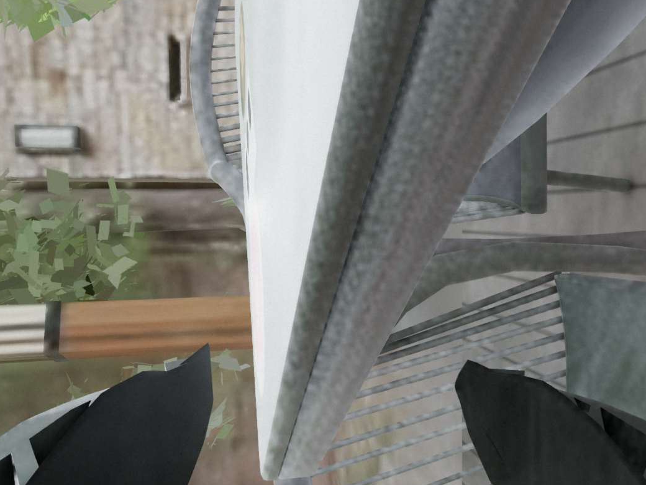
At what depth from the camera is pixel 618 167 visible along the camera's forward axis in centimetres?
113.0

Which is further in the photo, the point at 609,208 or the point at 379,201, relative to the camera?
the point at 609,208

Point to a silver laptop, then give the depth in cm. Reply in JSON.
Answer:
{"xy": [356, 205], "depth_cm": 7.0}

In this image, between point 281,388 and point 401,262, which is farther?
point 281,388

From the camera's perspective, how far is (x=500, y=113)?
2.35 inches

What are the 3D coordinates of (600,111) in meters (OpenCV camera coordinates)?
(0.546, -0.257, 1.178)

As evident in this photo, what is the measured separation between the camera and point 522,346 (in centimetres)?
60.0

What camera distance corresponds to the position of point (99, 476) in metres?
0.071

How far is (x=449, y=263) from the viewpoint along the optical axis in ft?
1.940

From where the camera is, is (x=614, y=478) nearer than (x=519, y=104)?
Yes

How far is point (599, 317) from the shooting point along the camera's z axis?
53.9 cm

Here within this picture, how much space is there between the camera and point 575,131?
4.139 feet

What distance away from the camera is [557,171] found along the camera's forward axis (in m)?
1.043

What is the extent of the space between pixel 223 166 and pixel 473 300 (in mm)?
1054

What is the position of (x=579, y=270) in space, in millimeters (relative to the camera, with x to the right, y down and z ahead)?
(270, 29, 629)

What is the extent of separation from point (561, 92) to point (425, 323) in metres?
0.501

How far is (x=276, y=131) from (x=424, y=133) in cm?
6.1

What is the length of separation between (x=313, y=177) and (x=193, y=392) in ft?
0.171
